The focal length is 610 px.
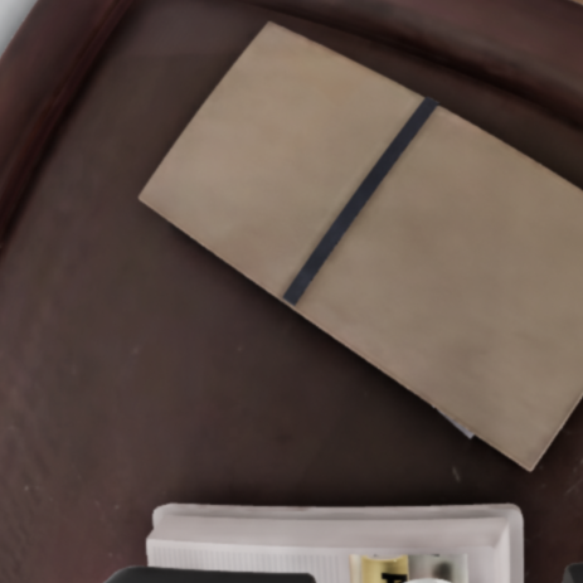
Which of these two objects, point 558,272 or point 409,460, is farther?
point 409,460

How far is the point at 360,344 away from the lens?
181 millimetres

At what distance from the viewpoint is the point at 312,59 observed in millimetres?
204

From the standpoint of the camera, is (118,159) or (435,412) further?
(118,159)

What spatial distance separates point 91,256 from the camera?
0.244m

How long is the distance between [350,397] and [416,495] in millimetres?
39

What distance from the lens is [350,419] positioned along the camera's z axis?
0.199 meters

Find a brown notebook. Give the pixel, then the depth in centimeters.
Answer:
[267,179], 20.0 centimeters

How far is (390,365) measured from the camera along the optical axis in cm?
17.7

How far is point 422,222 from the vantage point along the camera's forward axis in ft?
0.595

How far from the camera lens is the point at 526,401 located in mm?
163

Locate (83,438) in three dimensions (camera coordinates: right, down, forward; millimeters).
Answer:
(-85, 56, 231)

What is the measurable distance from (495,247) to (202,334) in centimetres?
10.9

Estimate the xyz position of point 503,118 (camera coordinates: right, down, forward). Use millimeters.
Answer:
(73, -63, 202)

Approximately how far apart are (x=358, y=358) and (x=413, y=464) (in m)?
0.040

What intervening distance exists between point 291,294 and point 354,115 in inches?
2.45

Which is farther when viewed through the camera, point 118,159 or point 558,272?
point 118,159

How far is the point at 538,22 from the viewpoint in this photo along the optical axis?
0.593ft
